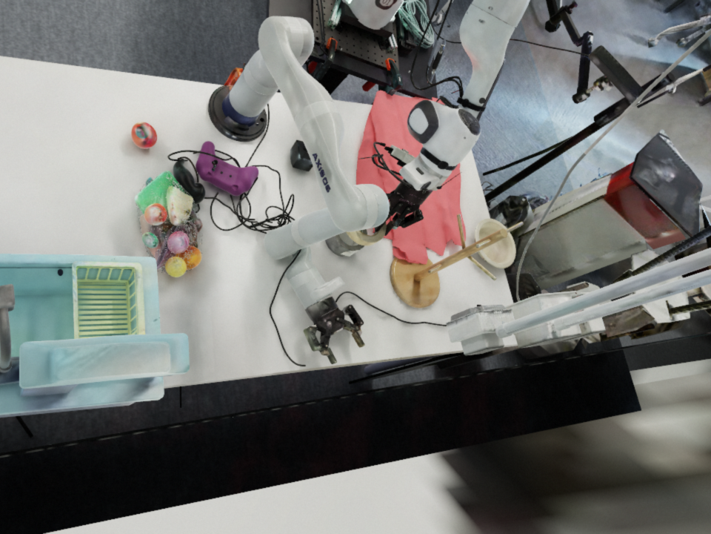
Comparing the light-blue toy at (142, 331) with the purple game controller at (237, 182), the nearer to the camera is the light-blue toy.
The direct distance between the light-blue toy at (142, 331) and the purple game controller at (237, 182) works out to forty-five centimetres.
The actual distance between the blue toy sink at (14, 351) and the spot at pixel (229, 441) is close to one hundred three centimetres.
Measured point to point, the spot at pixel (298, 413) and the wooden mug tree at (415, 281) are eighty centimetres apart.
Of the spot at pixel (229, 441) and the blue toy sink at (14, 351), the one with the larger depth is the spot at pixel (229, 441).
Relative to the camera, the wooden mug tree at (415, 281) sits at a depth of one hundred sixty-six centimetres.
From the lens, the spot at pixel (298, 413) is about two hundred sixteen centimetres away.
